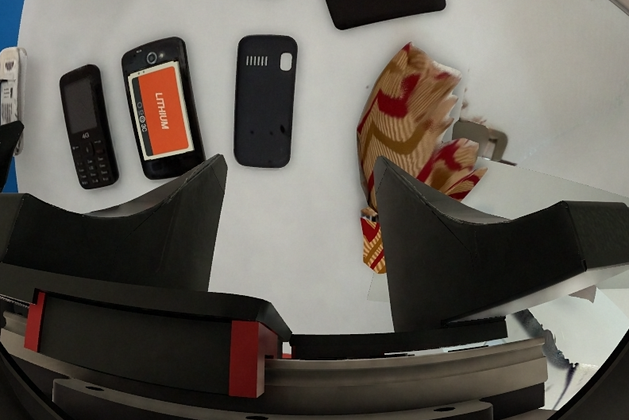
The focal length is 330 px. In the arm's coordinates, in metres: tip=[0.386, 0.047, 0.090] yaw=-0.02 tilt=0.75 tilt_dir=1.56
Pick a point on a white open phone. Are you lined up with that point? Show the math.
White open phone: at (14, 61)
Going straight down, the gripper lands at: (307, 119)
Error right in the image ≈ -0.310 m
Error up in the image ≈ 0.085 m
Image right, in the arm's axes = (cos(yaw), sin(yaw)) = (cos(-0.02), sin(-0.02)) = (1.000, -0.020)
Image up, in the arm's axes = (-sin(yaw), cos(yaw)) = (0.020, 1.000)
Move = error right × image right + error up × image up = -0.310 × (1.000, -0.020) + 0.085 × (0.020, 1.000) = (-0.308, 0.091) m
Target = tip + move = (0.386, 0.047) + (-0.308, 0.091) = (0.078, 0.138) m
Distance to move = √((-0.308)² + 0.091²) = 0.321 m
Lined up (within 0.02 m)? 0.321 ≥ 0.02, so no
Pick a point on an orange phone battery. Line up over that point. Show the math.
Orange phone battery: at (160, 134)
Going straight down, the gripper lands at: (307, 119)
Error right in the image ≈ -0.138 m
Error up in the image ≈ -0.011 m
Image right, in the arm's axes = (cos(yaw), sin(yaw)) = (cos(-0.02), sin(-0.02)) = (1.000, -0.020)
Image up, in the arm's axes = (-sin(yaw), cos(yaw)) = (0.020, 1.000)
Move = error right × image right + error up × image up = -0.138 × (1.000, -0.020) + (-0.011) × (0.020, 1.000) = (-0.138, -0.008) m
Target = tip + move = (0.386, 0.047) + (-0.138, -0.008) = (0.248, 0.039) m
Distance to move = √((-0.138)² + (-0.008)²) = 0.138 m
Lined up before moving (within 0.02 m)? 0.138 ≥ 0.02, so no
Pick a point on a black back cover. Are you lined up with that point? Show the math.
Black back cover: at (263, 114)
Going straight down, the gripper lands at: (307, 119)
Error right in the image ≈ -0.040 m
Error up in the image ≈ 0.003 m
Image right, in the arm's axes = (cos(yaw), sin(yaw)) = (cos(-0.02), sin(-0.02)) = (1.000, -0.020)
Image up, in the arm's axes = (-sin(yaw), cos(yaw)) = (0.020, 1.000)
Move = error right × image right + error up × image up = -0.040 × (1.000, -0.020) + 0.003 × (0.020, 1.000) = (-0.040, 0.004) m
Target = tip + move = (0.386, 0.047) + (-0.040, 0.004) = (0.346, 0.051) m
Distance to move = √((-0.040)² + 0.004²) = 0.040 m
Lined up (within 0.02 m)? 0.040 ≥ 0.02, so no
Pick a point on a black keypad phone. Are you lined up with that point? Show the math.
Black keypad phone: at (91, 149)
Going straight down, the gripper lands at: (307, 119)
Error right in the image ≈ -0.222 m
Error up in the image ≈ -0.020 m
Image right, in the arm's axes = (cos(yaw), sin(yaw)) = (cos(-0.02), sin(-0.02)) = (1.000, -0.020)
Image up, in the arm's axes = (-sin(yaw), cos(yaw)) = (0.020, 1.000)
Move = error right × image right + error up × image up = -0.222 × (1.000, -0.020) + (-0.020) × (0.020, 1.000) = (-0.222, -0.016) m
Target = tip + move = (0.386, 0.047) + (-0.222, -0.016) = (0.164, 0.031) m
Distance to move = √((-0.222)² + (-0.016)²) = 0.223 m
Lined up (within 0.02 m)? 0.223 ≥ 0.02, so no
